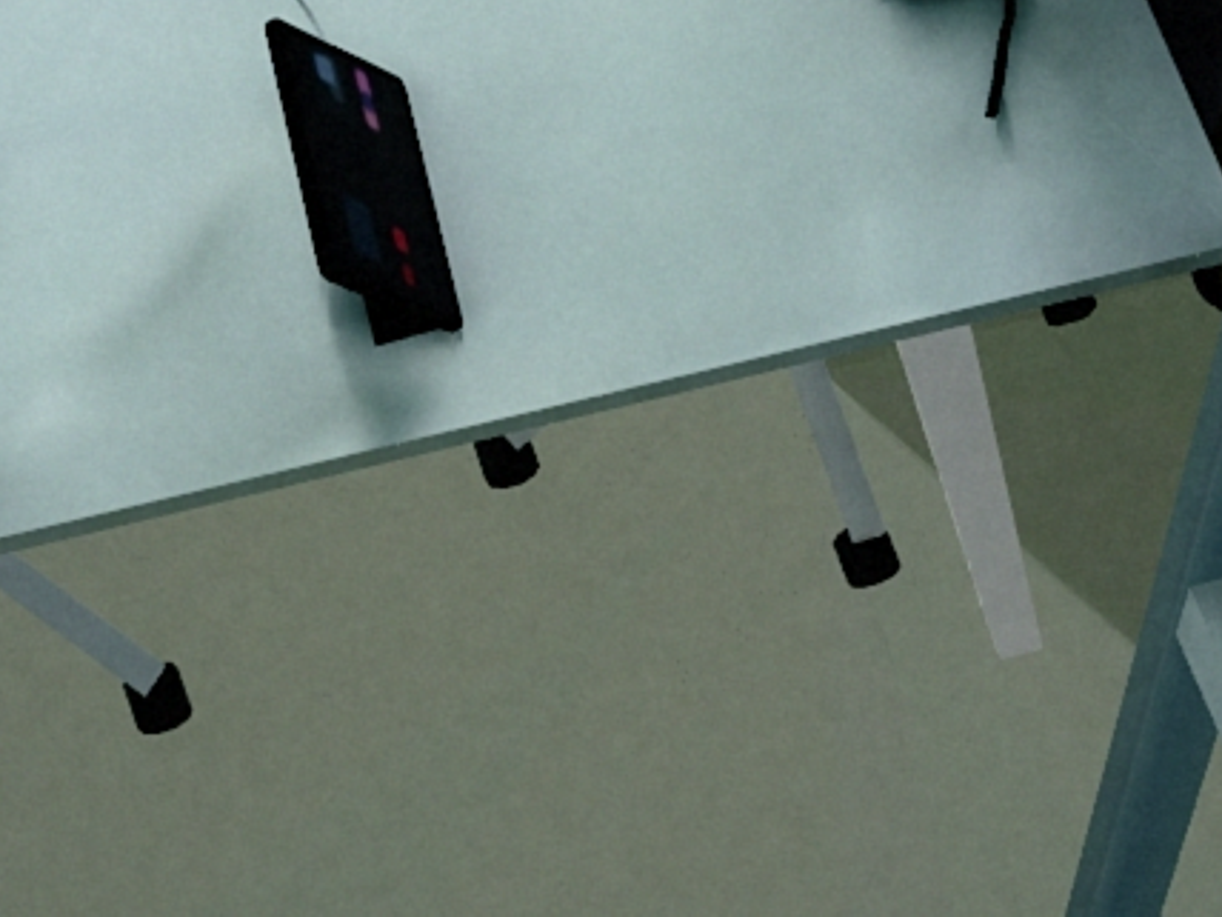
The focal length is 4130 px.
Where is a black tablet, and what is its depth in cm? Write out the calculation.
Pixel: (349, 118)
Edge pixels: (329, 42), (401, 339)
Size in pixels = sqrt((401 - 329)^2 + (339 - 42)^2) = 306 px
True size ≈ 23.4 cm
Depth = focal length * true size / size in pixels = 4130 * 23.4 / 306 = 315.8 cm
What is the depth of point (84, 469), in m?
2.945
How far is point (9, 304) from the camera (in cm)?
302.0
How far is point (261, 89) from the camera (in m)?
3.123
